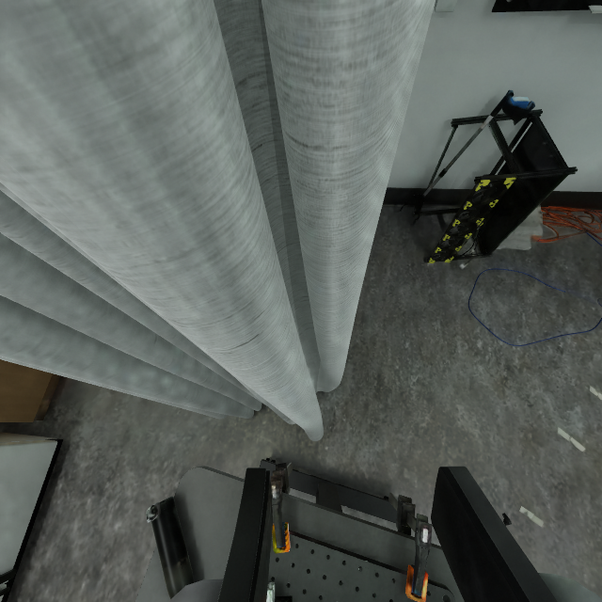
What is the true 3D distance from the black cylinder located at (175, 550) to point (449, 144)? 1.73m
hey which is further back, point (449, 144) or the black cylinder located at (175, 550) Point (449, 144)
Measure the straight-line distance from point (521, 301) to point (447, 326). 0.44m
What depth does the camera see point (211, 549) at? 0.49m
